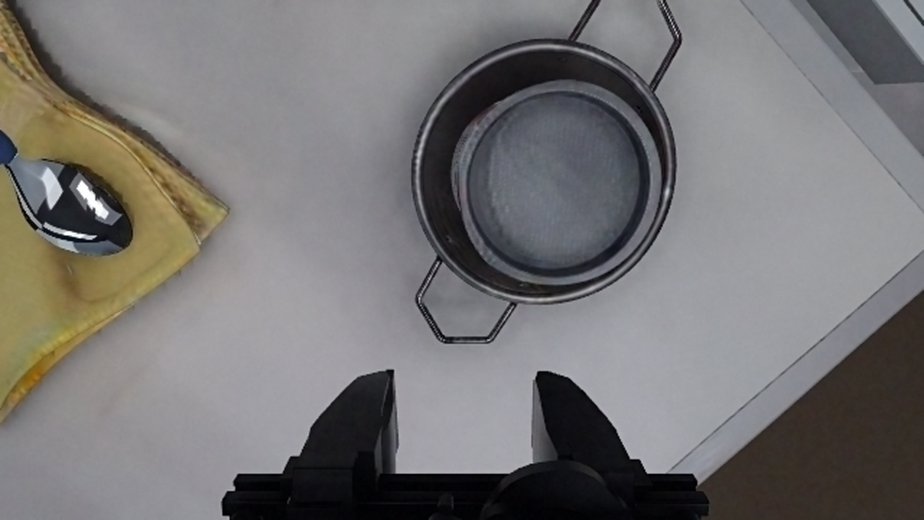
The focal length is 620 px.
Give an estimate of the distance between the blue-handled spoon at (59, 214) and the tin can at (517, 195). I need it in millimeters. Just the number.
176
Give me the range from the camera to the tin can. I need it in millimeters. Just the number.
208
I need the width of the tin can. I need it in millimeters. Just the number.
67
